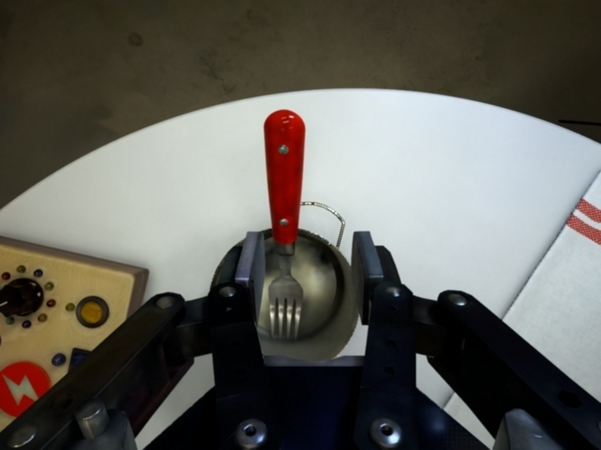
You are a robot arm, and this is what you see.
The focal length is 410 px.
Guess how far pixel (21, 38) is from the lens. 40.8 inches.
Guess how far the red-handled utensil at pixel (285, 135) is from the lens. 7.5 inches.
Guess how far pixel (520, 94) is from the lens. 41.5 inches.
Guess how far pixel (552, 304) is from the lens. 12.7 inches.
